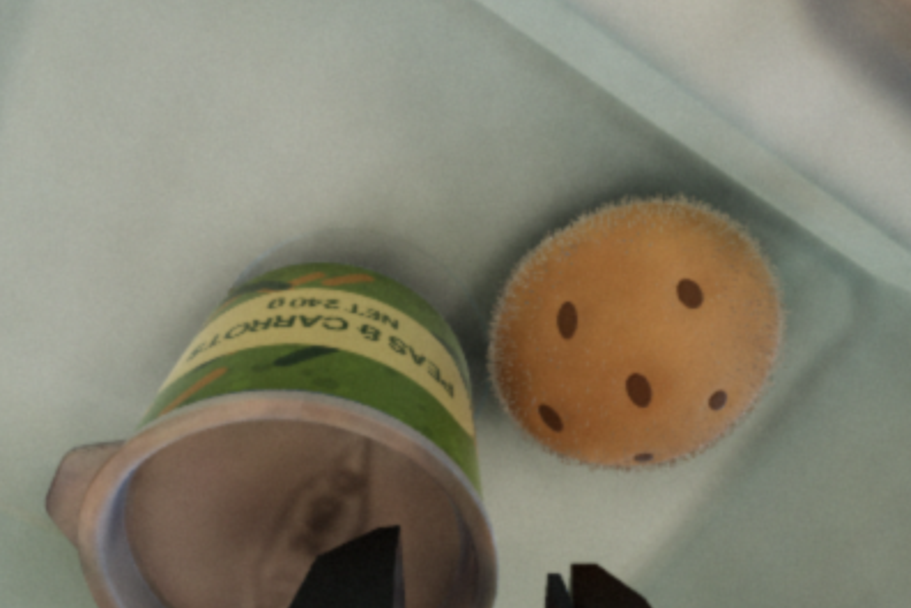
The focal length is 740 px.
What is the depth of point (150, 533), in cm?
12.1
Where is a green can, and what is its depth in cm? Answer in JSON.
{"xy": [240, 344], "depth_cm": 12.1}
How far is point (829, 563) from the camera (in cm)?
15.2
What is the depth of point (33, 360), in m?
0.167
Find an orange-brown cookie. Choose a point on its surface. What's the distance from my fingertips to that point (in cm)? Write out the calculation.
Where the fingertips would meet: pixel (474, 604), depth ≈ 11.3 cm
Orange-brown cookie: pixel (672, 367), depth ≈ 13.2 cm
Ahead = object depth - fingertip depth = 13.2 - 11.3 = 1.9 cm
Right of the fingertips ≈ 3.6 cm
Down from the fingertips ≈ -3.6 cm
Distance = √(ahead² + right² + down²) = √(1.9² + 3.6² + (-3.6)²) = 5.4 cm
